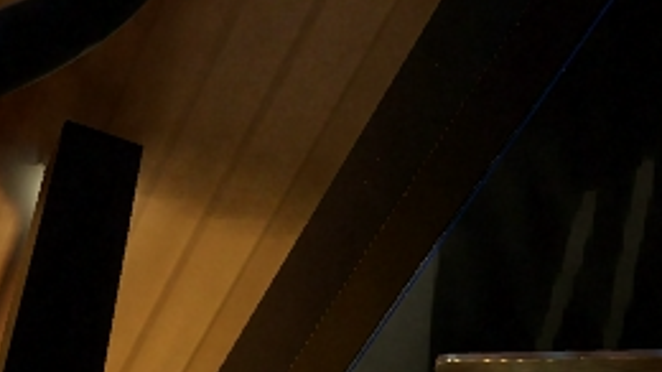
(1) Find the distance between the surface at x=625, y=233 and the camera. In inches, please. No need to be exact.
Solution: about 7 in
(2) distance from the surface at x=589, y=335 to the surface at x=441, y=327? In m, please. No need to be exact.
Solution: about 0.02 m
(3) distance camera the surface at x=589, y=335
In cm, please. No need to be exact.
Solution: about 20 cm
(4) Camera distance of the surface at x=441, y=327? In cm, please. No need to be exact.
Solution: about 20 cm
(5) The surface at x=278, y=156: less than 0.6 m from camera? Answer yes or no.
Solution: no
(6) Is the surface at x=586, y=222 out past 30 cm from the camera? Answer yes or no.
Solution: no
